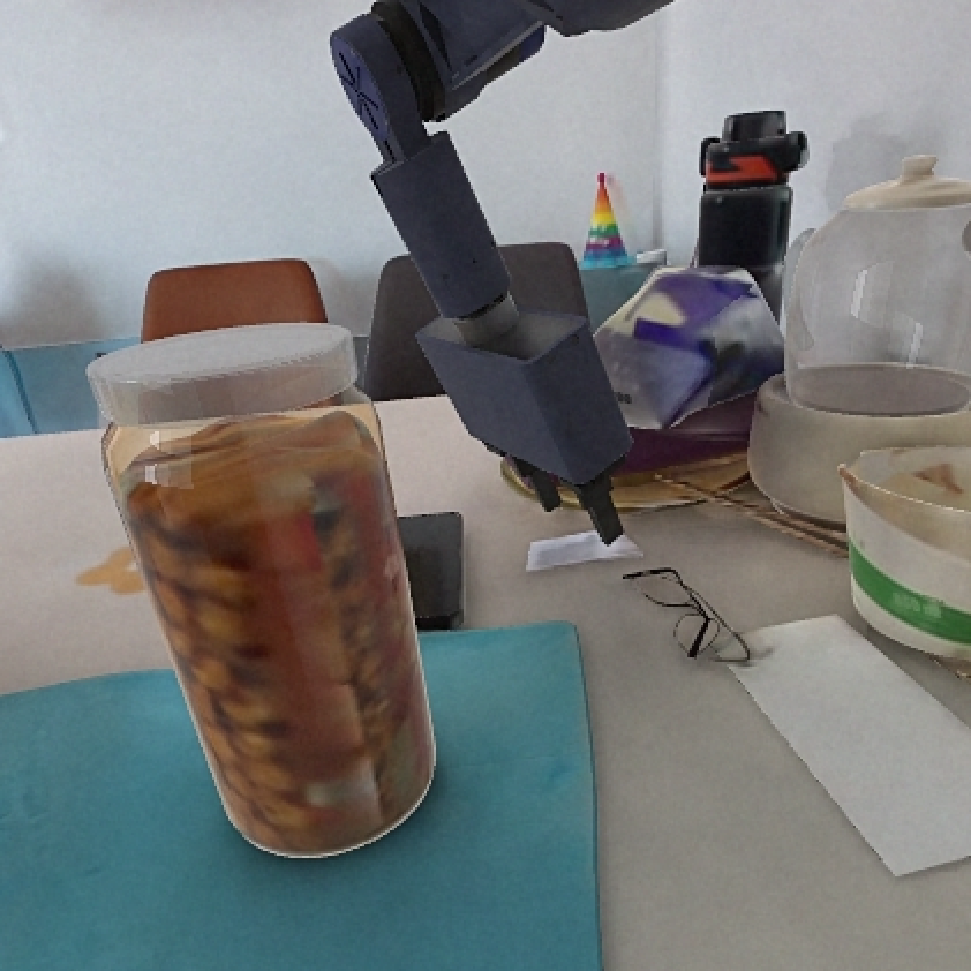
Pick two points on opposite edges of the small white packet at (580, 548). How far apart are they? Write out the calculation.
Actual size ≈ 7.9 cm
Endpoints: (528, 555), (631, 542)
Apparent size = √((631 - 528)² + (555 - 542)²) = 104 px
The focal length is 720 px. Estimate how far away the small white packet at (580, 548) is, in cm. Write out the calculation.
Distance = focal length × actual size / apparent size = 720 × 7.9 / 104 = 54.7 cm
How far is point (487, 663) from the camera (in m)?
0.427
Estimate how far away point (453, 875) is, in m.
0.297
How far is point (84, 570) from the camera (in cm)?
59.4
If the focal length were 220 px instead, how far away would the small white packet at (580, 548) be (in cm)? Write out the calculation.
Distance = focal length × actual size / apparent size = 220 × 7.9 / 104 = 16.7 cm
